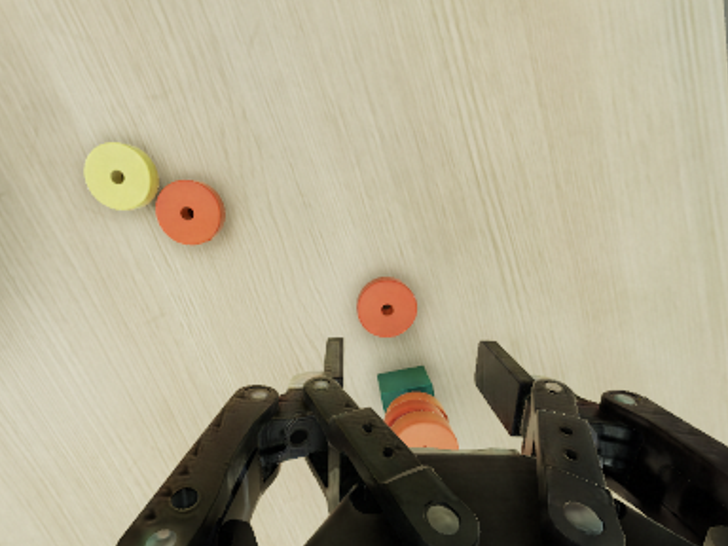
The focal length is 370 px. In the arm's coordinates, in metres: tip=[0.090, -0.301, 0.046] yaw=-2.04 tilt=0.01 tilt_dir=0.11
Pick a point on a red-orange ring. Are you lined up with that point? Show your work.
Red-orange ring: pixel (404, 306)
Where the gripper would land: (388, 306)
Offset right in the image ≈ 0.008 m
Offset up in the image ≈ 0.004 m
Image right, in the arm's axes = (cos(yaw), sin(yaw)) = (cos(-2.04), sin(-2.04)) = (-0.452, -0.892)
Image up, in the arm's axes = (-sin(yaw), cos(yaw)) = (0.892, -0.452)
Move = offset right × image right + offset up × image up = 0.008 × (-0.452, -0.892) + 0.004 × (0.892, -0.452) = (0.000, -0.009) m
New position = tip + move = (0.090, -0.301) + (0.000, -0.009) = (0.090, -0.310) m
Length of the move = √(0.000² + (-0.009)²) = 0.009 m
Lined up (within 0.02 m)? 0.009 < 0.02, so yes
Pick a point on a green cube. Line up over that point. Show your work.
Green cube: pixel (389, 382)
Where the gripper would land: (388, 306)
Offset right in the image ≈ 0.001 m
Offset up in the image ≈ -0.046 m
Image right, in the arm's axes = (cos(yaw), sin(yaw)) = (cos(-2.04), sin(-2.04)) = (-0.452, -0.892)
Image up, in the arm's axes = (-sin(yaw), cos(yaw)) = (0.892, -0.452)
Move = offset right × image right + offset up × image up = 0.001 × (-0.452, -0.892) + (-0.046) × (0.892, -0.452) = (-0.041, 0.020) m
New position = tip + move = (0.090, -0.301) + (-0.041, 0.020) = (0.049, -0.281) m
Length of the move = √((-0.041)² + 0.020²) = 0.046 m
Lined up to begin with (within 0.02 m)? 0.046 ≥ 0.02, so no
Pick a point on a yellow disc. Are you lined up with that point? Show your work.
Yellow disc: pixel (127, 190)
Where the gripper would land: (388, 306)
Offset right in the image ≈ -0.148 m
Offset up in the image ≈ 0.067 m
Image right, in the arm's axes = (cos(yaw), sin(yaw)) = (cos(-2.04), sin(-2.04)) = (-0.452, -0.892)
Image up, in the arm's axes = (-sin(yaw), cos(yaw)) = (0.892, -0.452)
Move = offset right × image right + offset up × image up = -0.148 × (-0.452, -0.892) + 0.067 × (0.892, -0.452) = (0.127, 0.102) m
New position = tip + move = (0.090, -0.301) + (0.127, 0.102) = (0.217, -0.199) m
Length of the move = √(0.127² + 0.102²) = 0.163 m
Lined up (within 0.02 m)? 0.163 ≥ 0.02, so no
